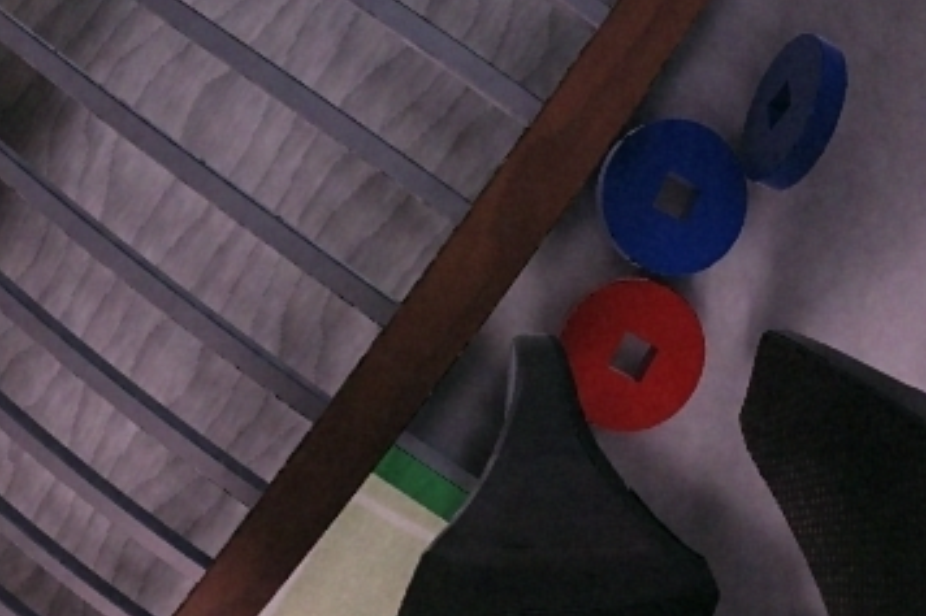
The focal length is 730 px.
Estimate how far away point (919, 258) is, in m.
0.136
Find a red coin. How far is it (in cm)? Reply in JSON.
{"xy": [659, 310], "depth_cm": 13.3}
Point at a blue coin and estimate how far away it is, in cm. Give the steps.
Pixel: (646, 248)
Edge pixels: (671, 120), (671, 275)
Size in pixels = 275 - 120 = 155 px
True size ≈ 2.9 cm
Distance = focal length · true size / size in pixels = 730 · 2.9 / 155 = 13.7 cm
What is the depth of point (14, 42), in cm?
7.5
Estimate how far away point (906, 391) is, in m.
0.088
